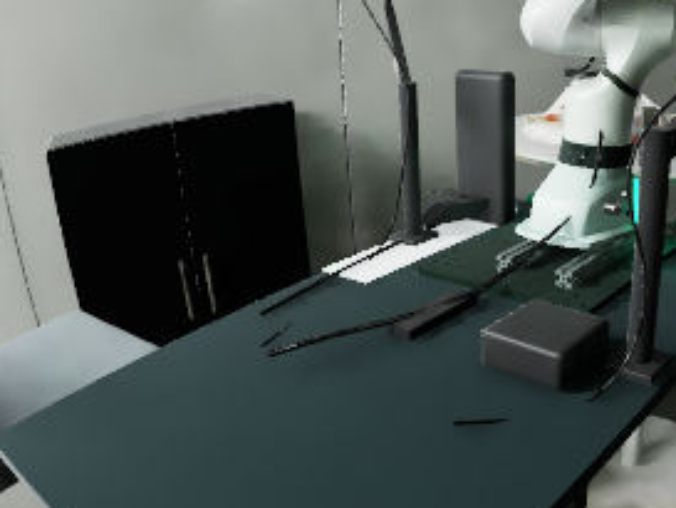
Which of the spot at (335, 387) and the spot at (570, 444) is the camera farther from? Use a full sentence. Between the spot at (335, 387) and the spot at (570, 444), the more distant from the lens is the spot at (335, 387).
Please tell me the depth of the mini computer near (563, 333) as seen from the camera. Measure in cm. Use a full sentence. From where the picture was taken, the mini computer near (563, 333) is about 74.2 cm away.
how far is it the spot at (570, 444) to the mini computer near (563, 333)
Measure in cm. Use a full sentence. Taking depth into account, the spot at (570, 444) and the mini computer near (563, 333) are 15.4 cm apart.
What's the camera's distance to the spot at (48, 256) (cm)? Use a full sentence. The depth of the spot at (48, 256) is 188.0 cm.
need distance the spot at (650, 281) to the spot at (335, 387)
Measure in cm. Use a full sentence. A string stretched from the spot at (650, 281) to the spot at (335, 387) would measure 37.3 cm.
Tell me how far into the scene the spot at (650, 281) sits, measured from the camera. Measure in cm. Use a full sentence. From the lens, the spot at (650, 281) is about 69.6 cm away.
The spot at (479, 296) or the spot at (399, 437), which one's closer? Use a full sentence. Measured from the camera, the closer of the spot at (399, 437) and the spot at (479, 296) is the spot at (399, 437).
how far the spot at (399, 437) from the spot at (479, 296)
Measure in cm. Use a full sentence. A string stretched from the spot at (399, 437) to the spot at (479, 296) would measure 36.3 cm.
